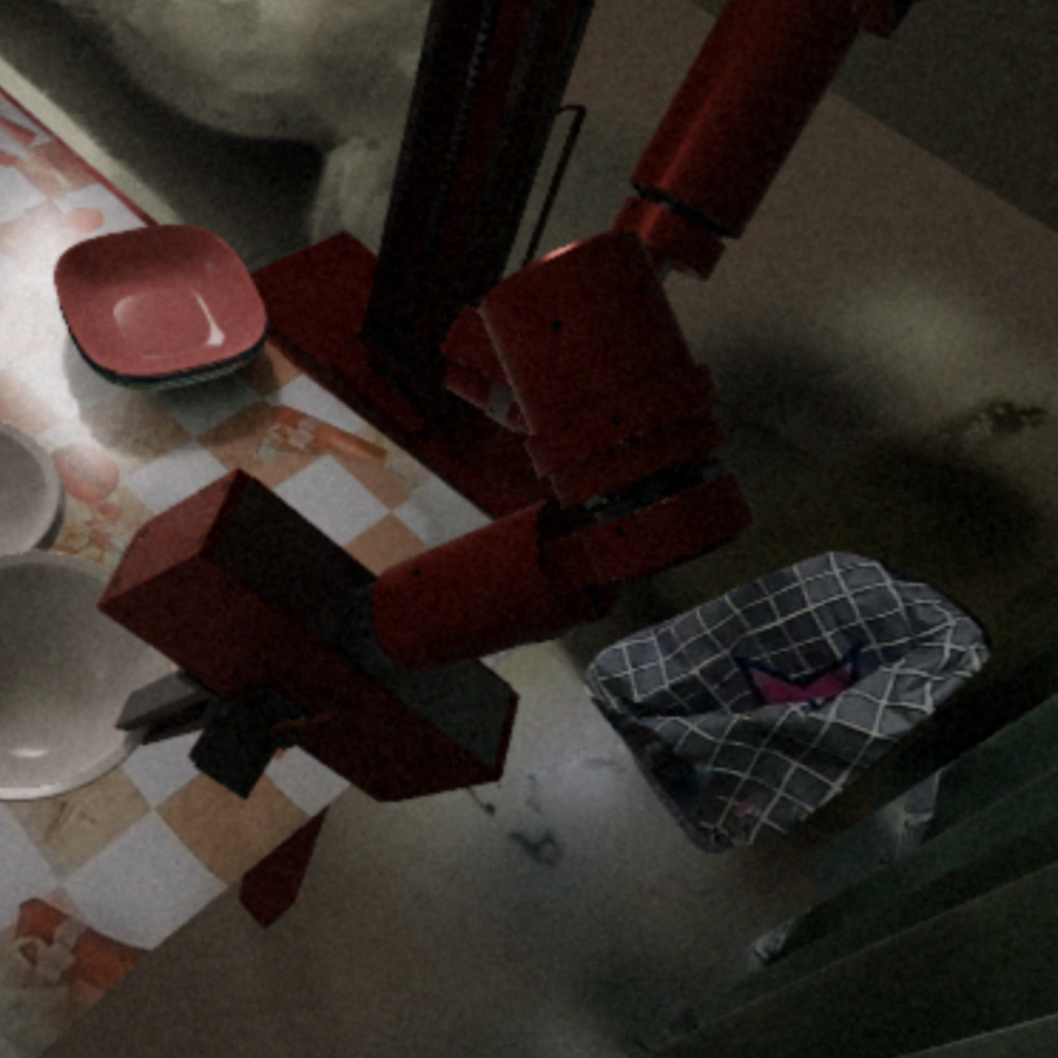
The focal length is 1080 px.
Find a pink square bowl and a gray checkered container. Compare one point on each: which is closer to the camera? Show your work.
Pink square bowl: at (177, 271), depth ≈ 86.0 cm
Gray checkered container: at (809, 666), depth ≈ 118.6 cm
Depths: 86.0 < 118.6
Answer: pink square bowl
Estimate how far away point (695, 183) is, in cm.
53.4
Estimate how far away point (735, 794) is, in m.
1.149
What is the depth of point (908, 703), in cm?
110.4
